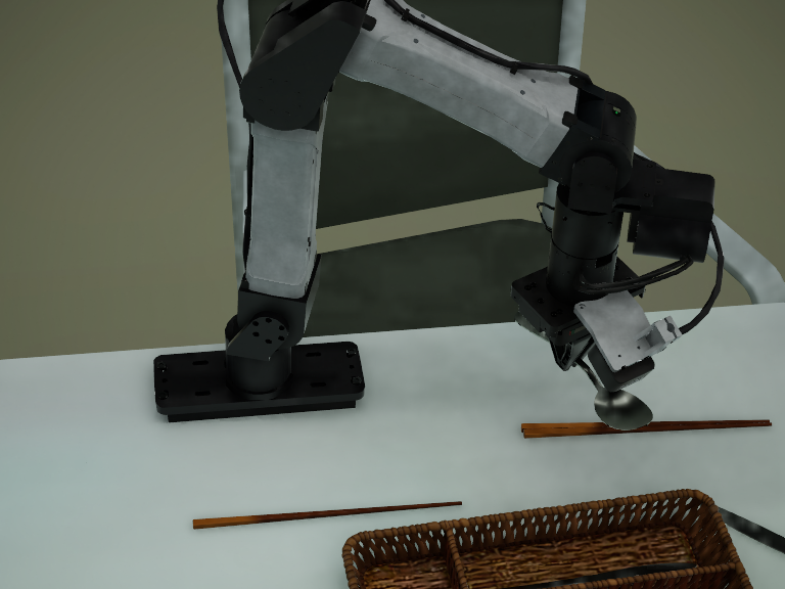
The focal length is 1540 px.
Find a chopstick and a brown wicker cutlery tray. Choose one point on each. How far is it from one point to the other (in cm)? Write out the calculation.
Chopstick: pixel (588, 431), depth ≈ 148.1 cm
Brown wicker cutlery tray: pixel (632, 537), depth ≈ 139.4 cm
Offset across the image ≈ 9.3 cm
Depth offset = 148.1 − 139.4 = 8.7 cm
Total distance = √(offset across the image² + depth offset²) = √(9.3² + 8.7²) = 12.7 cm
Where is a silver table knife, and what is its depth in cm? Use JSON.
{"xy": [734, 519], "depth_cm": 141.6}
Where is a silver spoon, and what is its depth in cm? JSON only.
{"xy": [624, 418], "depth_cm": 136.0}
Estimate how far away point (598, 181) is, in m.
1.21
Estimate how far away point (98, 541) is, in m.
1.37
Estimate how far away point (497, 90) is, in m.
1.18
